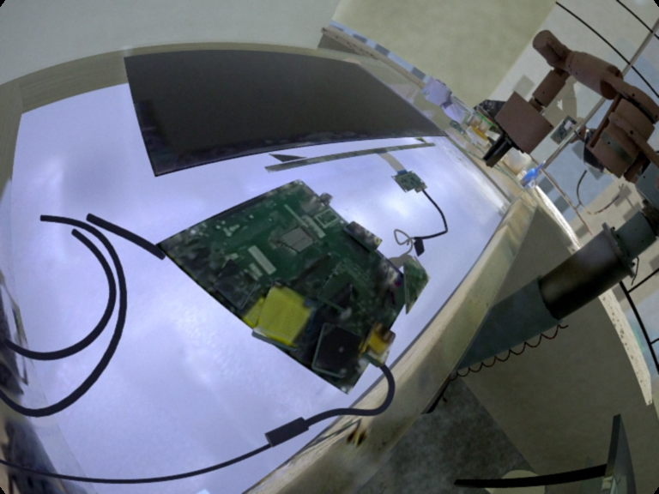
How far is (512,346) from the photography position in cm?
78.3

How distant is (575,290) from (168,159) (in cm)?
95.1

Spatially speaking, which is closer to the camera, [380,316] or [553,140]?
[380,316]

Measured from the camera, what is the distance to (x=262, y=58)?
1.775 ft

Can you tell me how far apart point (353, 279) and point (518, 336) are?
808 millimetres

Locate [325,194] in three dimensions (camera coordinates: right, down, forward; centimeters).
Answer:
(-0.4, -6.0, 31.6)

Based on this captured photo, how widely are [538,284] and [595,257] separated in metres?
0.21

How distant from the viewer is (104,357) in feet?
0.47

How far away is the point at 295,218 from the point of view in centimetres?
27.9

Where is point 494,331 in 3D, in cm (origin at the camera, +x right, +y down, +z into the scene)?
(55.9, 28.6, 80.9)

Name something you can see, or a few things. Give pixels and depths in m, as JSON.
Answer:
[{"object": "green circuit board", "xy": [295, 263], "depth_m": 0.247}, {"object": "black lcd panel", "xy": [188, 107], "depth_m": 0.337}, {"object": "black cord", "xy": [276, 437], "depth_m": 0.157}]

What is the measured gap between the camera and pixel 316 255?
10.29 inches

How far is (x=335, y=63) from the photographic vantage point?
70.1cm

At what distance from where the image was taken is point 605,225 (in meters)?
0.50

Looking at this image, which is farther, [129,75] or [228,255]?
[129,75]

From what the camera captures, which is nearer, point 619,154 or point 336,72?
point 619,154

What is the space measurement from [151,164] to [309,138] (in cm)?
22.6

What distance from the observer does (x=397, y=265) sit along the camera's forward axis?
1.010 ft
